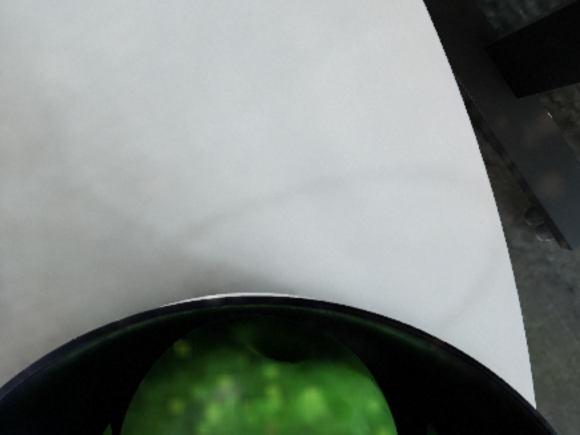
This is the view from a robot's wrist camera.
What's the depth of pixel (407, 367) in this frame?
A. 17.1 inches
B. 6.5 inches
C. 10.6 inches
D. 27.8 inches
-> B.
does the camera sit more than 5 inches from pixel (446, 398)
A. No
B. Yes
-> B.
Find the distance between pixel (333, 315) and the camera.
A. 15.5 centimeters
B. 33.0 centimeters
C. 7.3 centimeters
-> A.
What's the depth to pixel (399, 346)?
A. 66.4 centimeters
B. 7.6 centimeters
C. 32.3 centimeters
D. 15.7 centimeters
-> D.
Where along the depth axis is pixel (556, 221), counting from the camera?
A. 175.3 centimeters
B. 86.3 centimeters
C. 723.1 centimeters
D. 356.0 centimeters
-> B.
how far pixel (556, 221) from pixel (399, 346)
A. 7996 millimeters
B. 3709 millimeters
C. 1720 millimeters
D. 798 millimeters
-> D.
